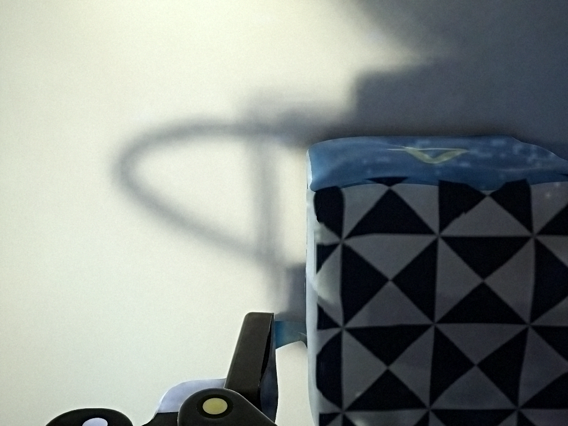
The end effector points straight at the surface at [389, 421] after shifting 1.2 cm left and 3.6 cm down.
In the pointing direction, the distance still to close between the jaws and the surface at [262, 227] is 9.6 cm.
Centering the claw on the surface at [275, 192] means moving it 5.0 cm left and 0.8 cm up.
